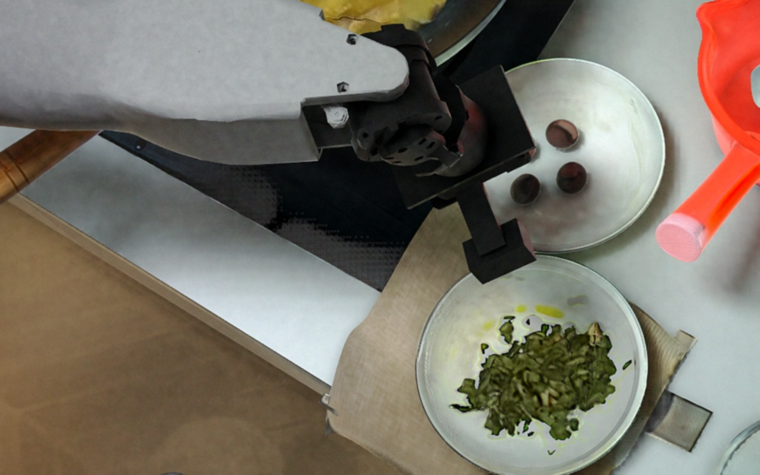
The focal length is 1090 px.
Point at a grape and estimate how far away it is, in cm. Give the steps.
Pixel: (565, 133)
Edge pixels: (545, 134), (578, 134)
Size in the image = 578 - 545 = 33 px
Physical size ~ 2.8 cm
Depth = focal length * physical size / size in the image = 1090 * 2.8 / 33 = 92.5 cm
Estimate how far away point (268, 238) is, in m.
0.977
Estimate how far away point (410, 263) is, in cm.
93.5
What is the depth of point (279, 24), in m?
0.632
